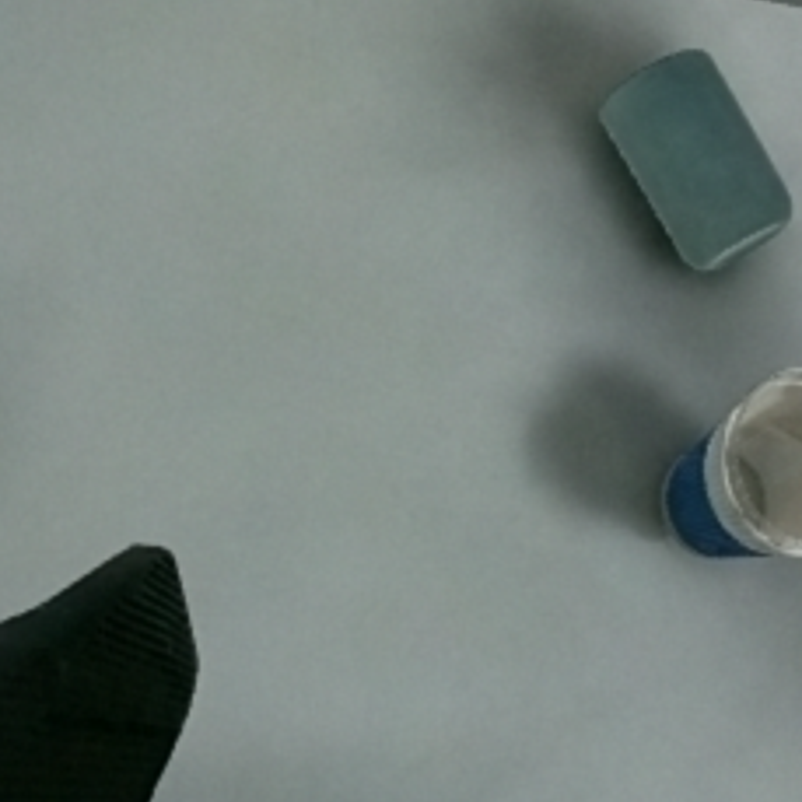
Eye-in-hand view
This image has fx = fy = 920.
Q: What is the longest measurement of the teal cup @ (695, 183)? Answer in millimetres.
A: 113
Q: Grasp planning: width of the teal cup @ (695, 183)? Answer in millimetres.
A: 66
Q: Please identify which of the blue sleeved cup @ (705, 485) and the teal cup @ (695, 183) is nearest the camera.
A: blue sleeved cup
